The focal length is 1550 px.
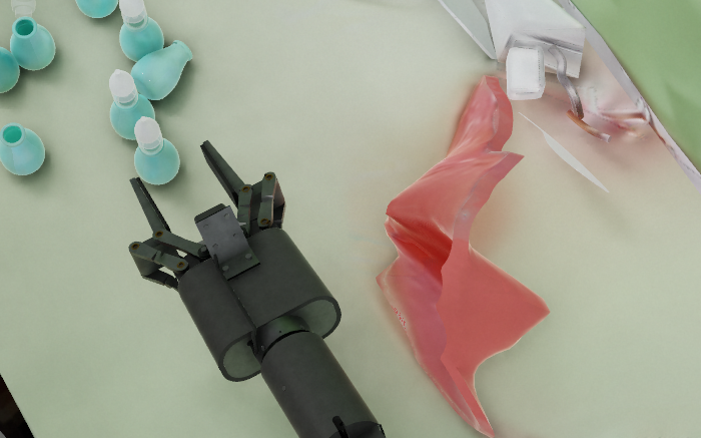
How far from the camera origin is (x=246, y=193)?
3.722 feet

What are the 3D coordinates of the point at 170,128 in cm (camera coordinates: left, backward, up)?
(15.1, -130.1, 7.5)

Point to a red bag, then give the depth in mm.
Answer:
(487, 307), 1161 mm

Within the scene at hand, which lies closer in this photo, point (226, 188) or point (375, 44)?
point (226, 188)

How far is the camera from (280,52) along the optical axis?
4.346ft

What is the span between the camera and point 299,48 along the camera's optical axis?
1.326m

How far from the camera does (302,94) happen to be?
131.1 cm

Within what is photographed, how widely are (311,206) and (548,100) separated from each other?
220 millimetres

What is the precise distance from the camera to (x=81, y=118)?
1305 mm

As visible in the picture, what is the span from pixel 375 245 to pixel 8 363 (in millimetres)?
307

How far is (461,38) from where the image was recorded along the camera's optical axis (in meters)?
1.329

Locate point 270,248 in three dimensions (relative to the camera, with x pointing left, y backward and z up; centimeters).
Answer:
(5.6, -108.7, -2.0)

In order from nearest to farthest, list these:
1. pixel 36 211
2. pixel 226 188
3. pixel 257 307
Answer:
pixel 257 307
pixel 226 188
pixel 36 211

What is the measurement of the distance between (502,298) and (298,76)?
0.284 meters

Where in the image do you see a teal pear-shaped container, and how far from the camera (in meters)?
[163,162], 1.252 meters

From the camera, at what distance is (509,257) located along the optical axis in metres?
1.261

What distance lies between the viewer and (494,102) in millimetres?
1271

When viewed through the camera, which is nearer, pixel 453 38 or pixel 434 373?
pixel 434 373

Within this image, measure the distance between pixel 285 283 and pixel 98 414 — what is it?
24.5cm
